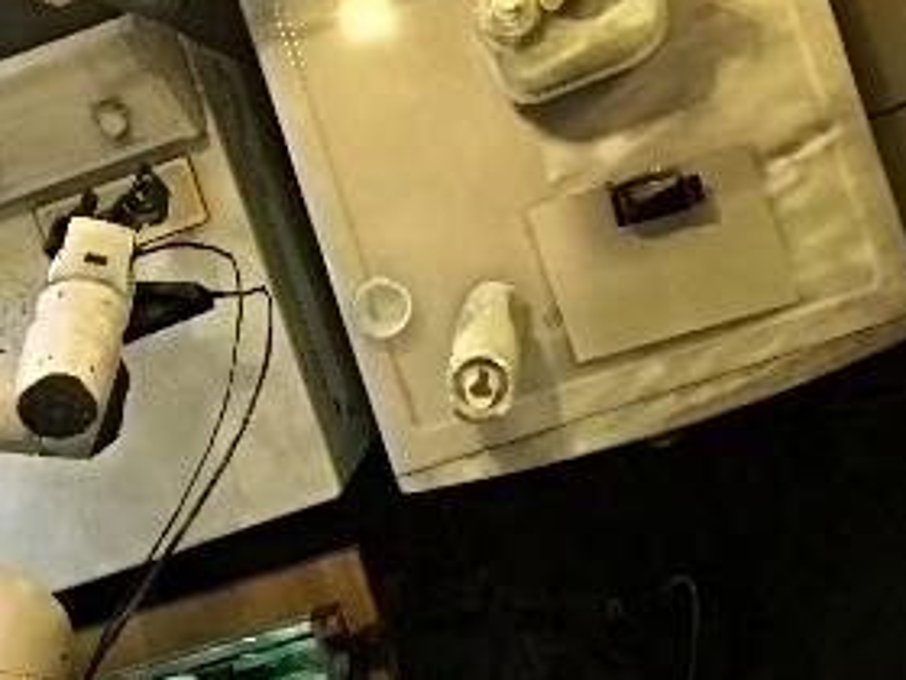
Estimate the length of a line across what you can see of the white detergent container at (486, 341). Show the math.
True span ≈ 7.5 cm
Edge pixels: (450, 350), (520, 356)
Apparent span = √((520 − 450)² + (356 − 350)²) = 70 px
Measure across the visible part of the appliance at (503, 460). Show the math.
True span ≈ 22.0 cm
Edge pixels: (401, 491), (571, 440)
Apparent span = √((571 − 401)² + (491 − 440)²) = 177 px
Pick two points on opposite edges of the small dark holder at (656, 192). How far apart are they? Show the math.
True span ≈ 10.8 cm
Edge pixels: (611, 205), (701, 181)
Apparent span = √((701 − 611)² + (205 − 181)²) = 93 px
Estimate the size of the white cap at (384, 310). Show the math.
True span ≈ 7.5 cm
Edge pixels: (359, 285), (404, 330)
Apparent span = √((404 − 359)² + (330 − 285)²) = 64 px
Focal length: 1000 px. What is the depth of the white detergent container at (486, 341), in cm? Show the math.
Distance from the camera = focal length × true span / apparent span = 1000 × 7.5 / 70 = 107.1 cm
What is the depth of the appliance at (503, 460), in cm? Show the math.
Distance from the camera = focal length × true span / apparent span = 1000 × 22.0 / 177 = 124.3 cm
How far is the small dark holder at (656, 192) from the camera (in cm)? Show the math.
Distance from the camera = focal length × true span / apparent span = 1000 × 10.8 / 93 = 116.1 cm
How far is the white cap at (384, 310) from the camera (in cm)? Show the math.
Distance from the camera = focal length × true span / apparent span = 1000 × 7.5 / 64 = 117.2 cm
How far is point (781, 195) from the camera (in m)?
1.208
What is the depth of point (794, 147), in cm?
120.6
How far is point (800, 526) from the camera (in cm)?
220.7
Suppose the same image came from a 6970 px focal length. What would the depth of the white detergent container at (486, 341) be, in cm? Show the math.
Distance from the camera = focal length × true span / apparent span = 6970 × 7.5 / 70 = 746.8 cm
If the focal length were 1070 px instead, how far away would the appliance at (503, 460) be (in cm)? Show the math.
Distance from the camera = focal length × true span / apparent span = 1070 × 22.0 / 177 = 133.0 cm
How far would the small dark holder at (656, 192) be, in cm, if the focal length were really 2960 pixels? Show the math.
Distance from the camera = focal length × true span / apparent span = 2960 × 10.8 / 93 = 343.7 cm
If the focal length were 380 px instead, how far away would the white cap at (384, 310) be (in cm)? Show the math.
Distance from the camera = focal length × true span / apparent span = 380 × 7.5 / 64 = 44.5 cm
